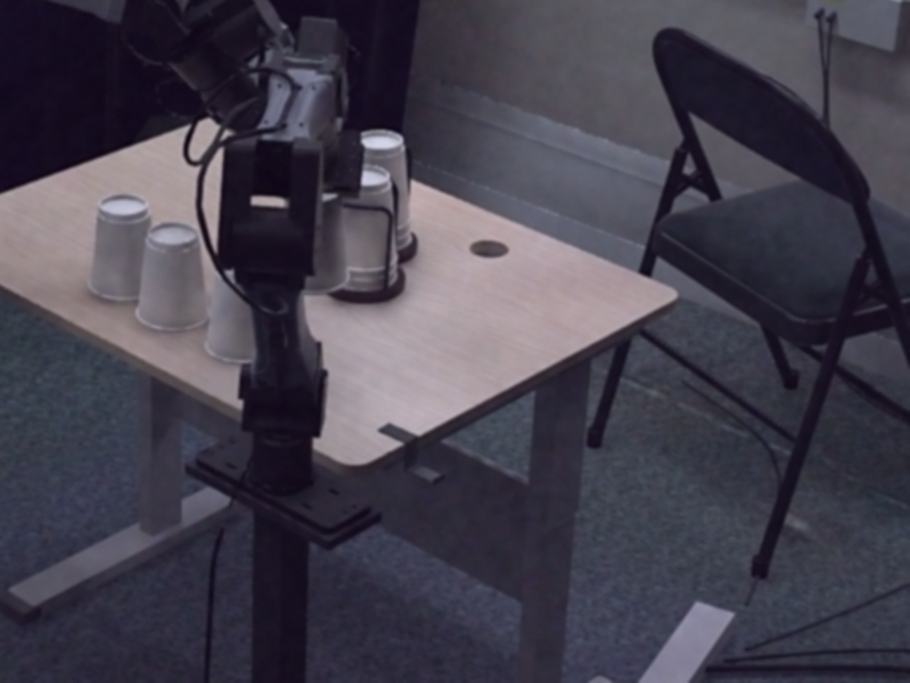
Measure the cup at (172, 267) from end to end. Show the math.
Physical size ≈ 13.1 cm
Edges: (172, 222), (172, 331)
Apparent size = 331 − 222 = 109 px
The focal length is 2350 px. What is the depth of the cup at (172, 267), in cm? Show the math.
Distance = focal length × physical size / apparent size = 2350 × 13.1 / 109 = 282.4 cm
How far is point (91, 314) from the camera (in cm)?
281.5
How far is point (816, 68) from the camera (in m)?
4.00
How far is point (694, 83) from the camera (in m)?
3.48
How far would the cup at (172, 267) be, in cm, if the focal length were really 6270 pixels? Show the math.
Distance = focal length × physical size / apparent size = 6270 × 13.1 / 109 = 753.6 cm
